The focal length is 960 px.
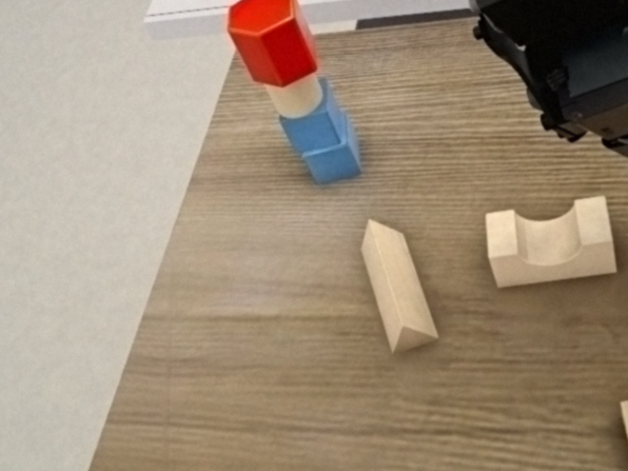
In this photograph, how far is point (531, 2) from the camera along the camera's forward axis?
251mm

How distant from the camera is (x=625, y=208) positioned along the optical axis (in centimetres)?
51.4

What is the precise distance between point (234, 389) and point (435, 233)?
0.14 meters

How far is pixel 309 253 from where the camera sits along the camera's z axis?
565 millimetres

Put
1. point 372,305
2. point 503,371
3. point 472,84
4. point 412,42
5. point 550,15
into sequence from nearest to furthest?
point 550,15
point 503,371
point 372,305
point 472,84
point 412,42

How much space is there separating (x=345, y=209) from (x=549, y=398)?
17.5 cm

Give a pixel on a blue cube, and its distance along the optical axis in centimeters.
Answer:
(321, 121), 55.3 centimeters

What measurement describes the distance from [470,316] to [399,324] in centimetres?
4.1

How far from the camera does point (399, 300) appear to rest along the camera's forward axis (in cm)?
50.1

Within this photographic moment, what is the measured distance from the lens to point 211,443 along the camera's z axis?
51.0 centimetres

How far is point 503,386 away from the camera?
1.562ft

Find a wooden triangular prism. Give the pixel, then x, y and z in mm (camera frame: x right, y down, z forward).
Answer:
[407,306], at (49, 37, 502)

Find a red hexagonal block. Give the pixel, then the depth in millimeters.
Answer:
(272, 23), 494 millimeters

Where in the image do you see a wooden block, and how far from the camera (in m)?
[525, 239], 0.497 m

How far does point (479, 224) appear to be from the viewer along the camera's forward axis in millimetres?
538

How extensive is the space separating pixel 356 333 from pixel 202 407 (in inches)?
3.68

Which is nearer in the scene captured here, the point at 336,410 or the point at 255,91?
the point at 336,410

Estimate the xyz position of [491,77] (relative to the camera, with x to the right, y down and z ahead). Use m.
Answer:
(0.112, -0.100, 0.602)

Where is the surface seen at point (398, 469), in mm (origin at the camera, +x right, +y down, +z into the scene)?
(41, 114, 468)

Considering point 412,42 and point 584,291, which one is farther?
point 412,42

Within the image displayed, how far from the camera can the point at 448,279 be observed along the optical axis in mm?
523
